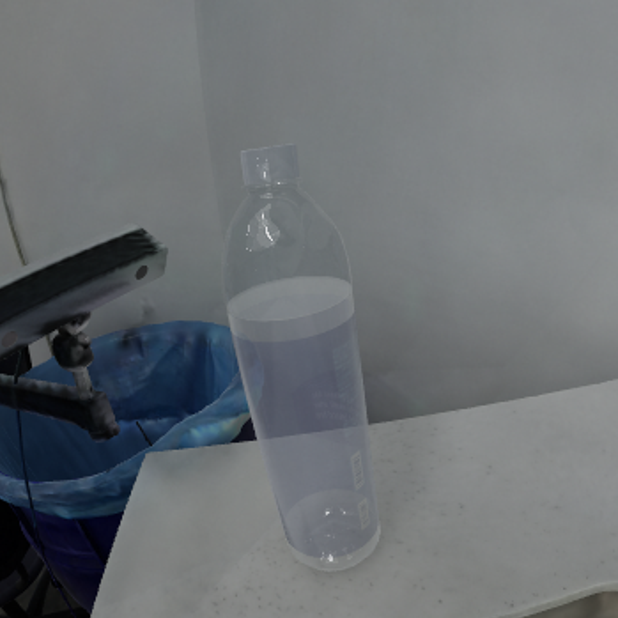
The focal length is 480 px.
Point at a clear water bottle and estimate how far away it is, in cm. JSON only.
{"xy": [296, 252], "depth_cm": 22.3}
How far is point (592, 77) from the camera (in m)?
0.45
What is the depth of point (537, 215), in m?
0.56
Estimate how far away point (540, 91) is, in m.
0.49
